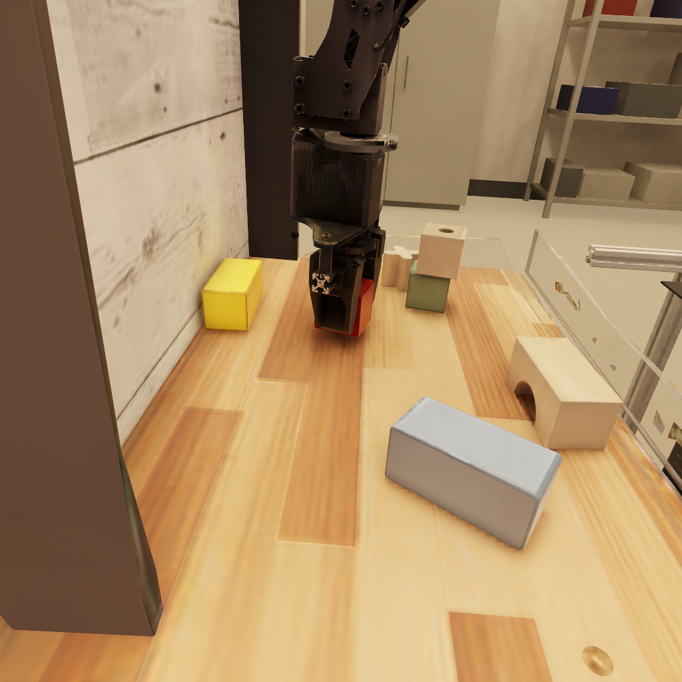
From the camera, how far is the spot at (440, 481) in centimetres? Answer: 19.6 cm
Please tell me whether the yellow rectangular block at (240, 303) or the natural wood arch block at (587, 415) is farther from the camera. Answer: the yellow rectangular block
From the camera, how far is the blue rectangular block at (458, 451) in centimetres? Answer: 19.0 cm
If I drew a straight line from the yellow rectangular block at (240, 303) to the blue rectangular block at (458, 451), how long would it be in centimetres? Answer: 17.7 cm
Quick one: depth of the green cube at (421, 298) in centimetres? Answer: 36.0 cm
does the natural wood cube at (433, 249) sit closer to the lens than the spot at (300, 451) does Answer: no
